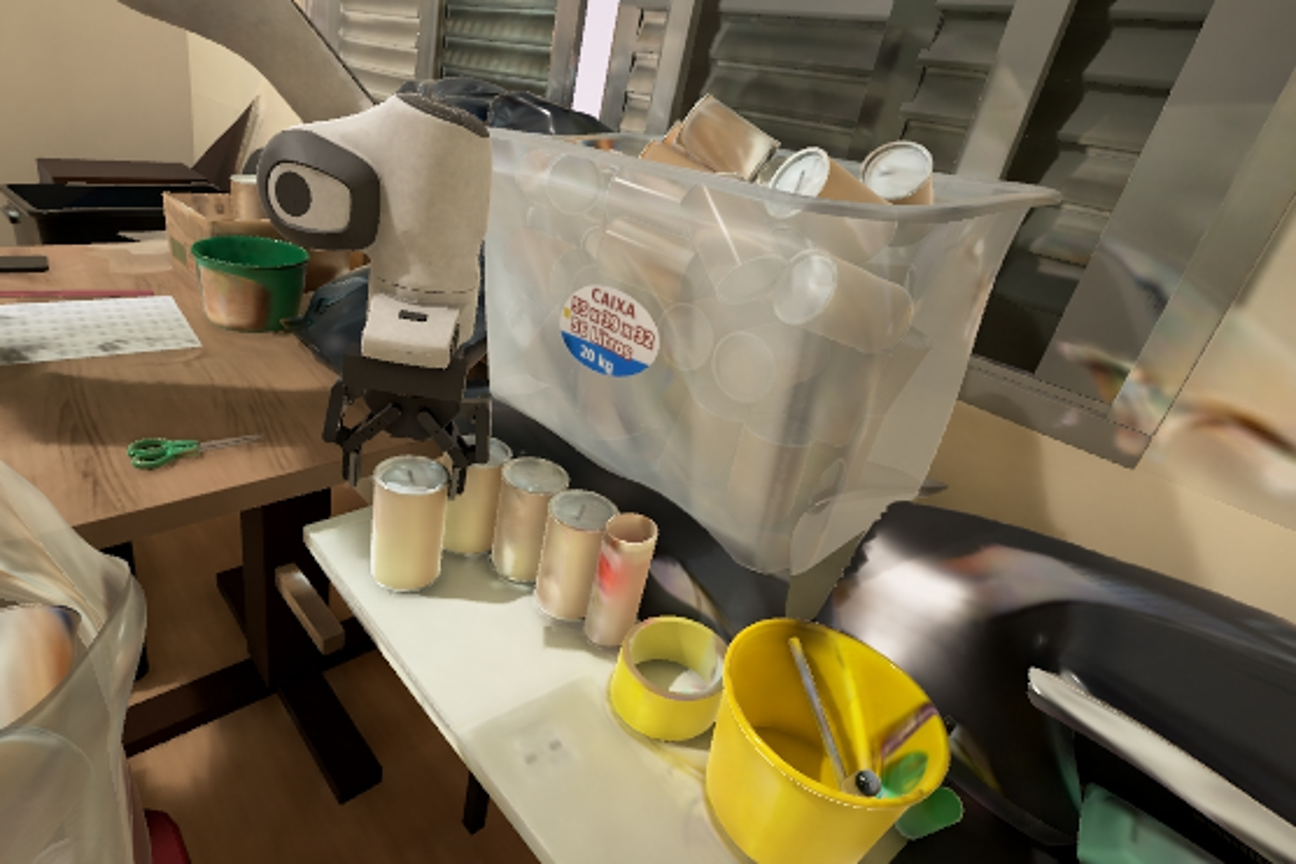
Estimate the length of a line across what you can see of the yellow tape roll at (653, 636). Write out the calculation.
True size ≈ 10.5 cm
Opposite edges: (655, 737), (685, 617)
Size in the image = √((685 − 655)² + (737 − 617)²) = 124 px
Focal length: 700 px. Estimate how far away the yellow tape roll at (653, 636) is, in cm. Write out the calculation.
Depth = focal length × true size / size in the image = 700 × 10.5 / 124 = 59.3 cm
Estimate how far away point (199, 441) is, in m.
0.732
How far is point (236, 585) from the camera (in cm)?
155.6
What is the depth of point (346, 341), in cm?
93.0
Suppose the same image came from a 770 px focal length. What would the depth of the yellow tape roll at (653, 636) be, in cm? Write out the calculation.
Depth = focal length × true size / size in the image = 770 × 10.5 / 124 = 65.2 cm
